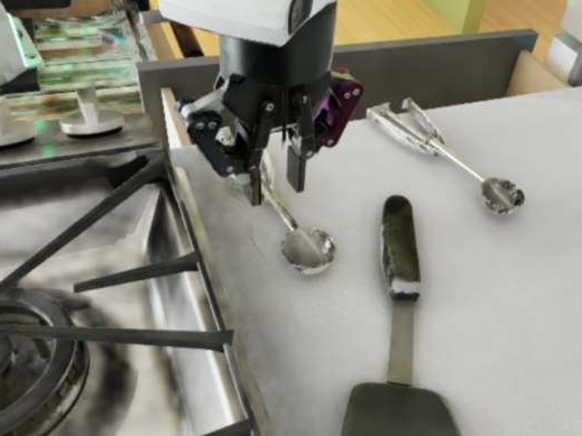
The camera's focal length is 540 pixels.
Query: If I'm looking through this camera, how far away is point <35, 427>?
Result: 14 inches
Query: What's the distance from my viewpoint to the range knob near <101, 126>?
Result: 20 inches
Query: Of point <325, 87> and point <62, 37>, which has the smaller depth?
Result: point <325, 87>
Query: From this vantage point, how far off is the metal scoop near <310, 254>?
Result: 18 inches
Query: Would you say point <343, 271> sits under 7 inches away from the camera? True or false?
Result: false
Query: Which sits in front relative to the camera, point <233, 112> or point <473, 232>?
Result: point <233, 112>
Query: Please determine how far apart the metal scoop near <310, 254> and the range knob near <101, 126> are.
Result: 9 inches
